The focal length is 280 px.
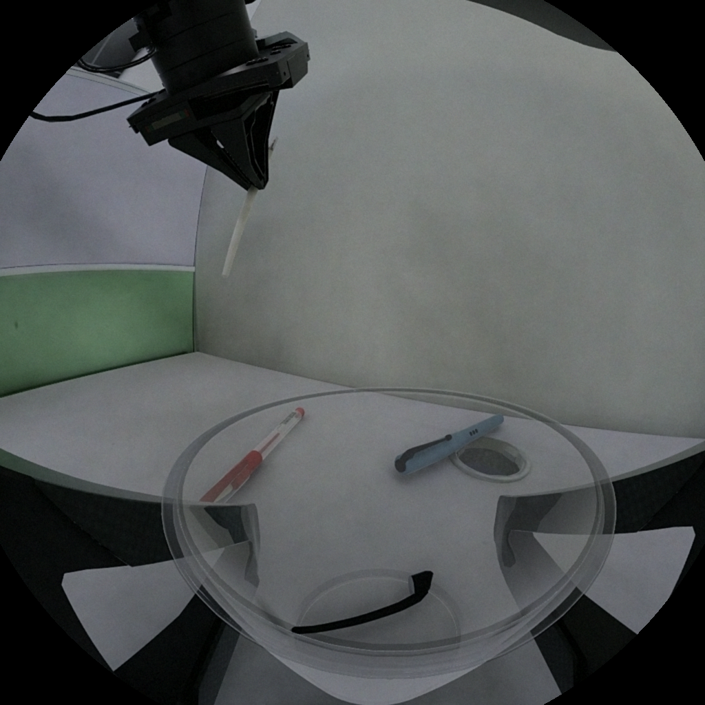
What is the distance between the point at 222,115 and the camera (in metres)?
0.092

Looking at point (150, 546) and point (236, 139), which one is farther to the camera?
point (236, 139)

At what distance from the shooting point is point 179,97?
0.252 ft

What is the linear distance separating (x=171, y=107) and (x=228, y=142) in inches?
1.67

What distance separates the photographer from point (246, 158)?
0.133 metres

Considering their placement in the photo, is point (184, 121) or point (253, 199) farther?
point (253, 199)

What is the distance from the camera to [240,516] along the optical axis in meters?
0.050

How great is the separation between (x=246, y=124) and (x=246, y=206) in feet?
0.208

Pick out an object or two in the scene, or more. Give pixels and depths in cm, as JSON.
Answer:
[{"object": "white pen", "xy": [249, 200], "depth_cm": 16.9}, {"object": "clear cup", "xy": [519, 477], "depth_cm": 5.2}]

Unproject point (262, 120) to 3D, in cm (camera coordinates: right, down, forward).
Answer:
(-6.1, -15.9, 13.5)

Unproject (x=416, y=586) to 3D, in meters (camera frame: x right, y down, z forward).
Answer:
(0.021, 0.077, 0.066)

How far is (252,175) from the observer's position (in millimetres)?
153

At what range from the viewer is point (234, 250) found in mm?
164

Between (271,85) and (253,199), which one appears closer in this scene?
(271,85)

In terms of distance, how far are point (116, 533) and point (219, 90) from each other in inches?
6.66

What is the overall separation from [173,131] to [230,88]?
0.141 feet

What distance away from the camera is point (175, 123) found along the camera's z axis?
0.299 feet

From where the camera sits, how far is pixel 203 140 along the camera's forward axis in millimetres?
111
